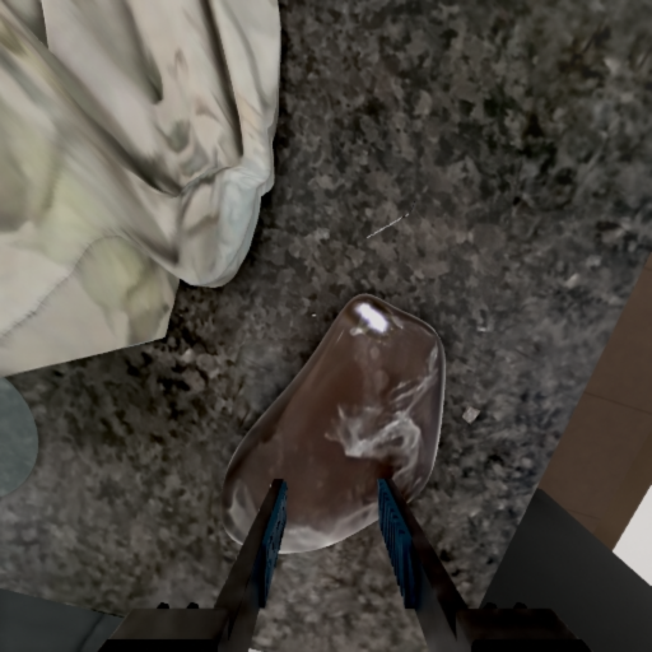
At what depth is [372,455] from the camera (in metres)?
0.15

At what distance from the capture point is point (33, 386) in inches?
7.16

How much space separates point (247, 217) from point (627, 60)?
11.50 inches

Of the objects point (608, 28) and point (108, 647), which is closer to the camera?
point (108, 647)

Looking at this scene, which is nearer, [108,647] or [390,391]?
[108,647]

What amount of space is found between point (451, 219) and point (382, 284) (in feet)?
0.24

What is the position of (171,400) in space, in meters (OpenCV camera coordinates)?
(-0.136, 0.065, 0.183)

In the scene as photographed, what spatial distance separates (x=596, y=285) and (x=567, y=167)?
9.6cm

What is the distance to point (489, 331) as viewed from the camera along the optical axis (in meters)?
0.17

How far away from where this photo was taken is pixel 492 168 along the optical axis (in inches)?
6.23

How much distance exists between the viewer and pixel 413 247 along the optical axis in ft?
0.54

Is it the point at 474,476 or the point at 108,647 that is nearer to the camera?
the point at 108,647

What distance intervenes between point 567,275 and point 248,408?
11.29 inches

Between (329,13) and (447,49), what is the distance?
0.09 m

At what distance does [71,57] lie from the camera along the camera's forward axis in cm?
10.6

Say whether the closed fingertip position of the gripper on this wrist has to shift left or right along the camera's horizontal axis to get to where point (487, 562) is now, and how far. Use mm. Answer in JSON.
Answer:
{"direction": "right", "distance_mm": 153}

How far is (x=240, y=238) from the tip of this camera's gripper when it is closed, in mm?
173

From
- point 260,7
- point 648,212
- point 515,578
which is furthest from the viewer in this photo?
point 515,578

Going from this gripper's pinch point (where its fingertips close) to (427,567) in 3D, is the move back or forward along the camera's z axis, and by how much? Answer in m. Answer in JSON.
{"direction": "back", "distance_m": 0.049}

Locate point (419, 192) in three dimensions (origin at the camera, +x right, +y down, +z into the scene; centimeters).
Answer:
(7.2, -10.3, 16.1)

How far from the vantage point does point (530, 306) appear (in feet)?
0.56

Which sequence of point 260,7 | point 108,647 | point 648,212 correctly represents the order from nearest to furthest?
point 108,647
point 260,7
point 648,212

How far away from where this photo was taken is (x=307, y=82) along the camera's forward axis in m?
0.15

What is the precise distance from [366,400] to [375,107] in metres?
0.21

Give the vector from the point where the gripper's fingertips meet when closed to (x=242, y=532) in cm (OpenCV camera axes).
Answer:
(-7.0, 6.2, 4.4)

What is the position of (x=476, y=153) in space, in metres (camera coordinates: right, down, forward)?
(0.114, -0.130, 0.157)

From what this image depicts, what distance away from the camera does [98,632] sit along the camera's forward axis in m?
0.27
